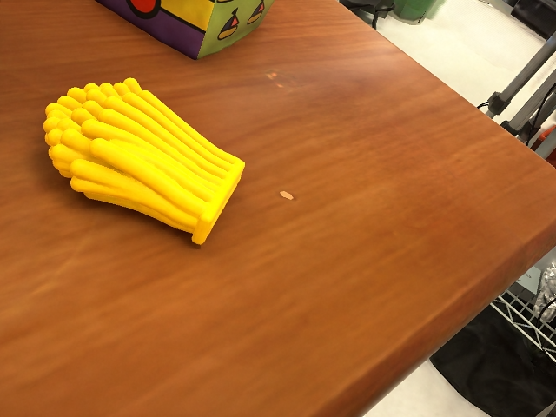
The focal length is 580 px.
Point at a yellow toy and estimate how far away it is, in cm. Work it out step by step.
Position in the image: (163, 167)
Opposite edges: (50, 103), (225, 204)
Size in pixels = sqrt((225 - 50)**2 + (204 - 103)**2) = 202 px
Real size ~ 6.6 cm
Distance = focal length * real size / size in pixels = 580 * 6.6 / 202 = 19.0 cm
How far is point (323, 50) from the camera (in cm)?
33.9
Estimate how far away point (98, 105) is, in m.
0.191
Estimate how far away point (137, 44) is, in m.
0.272
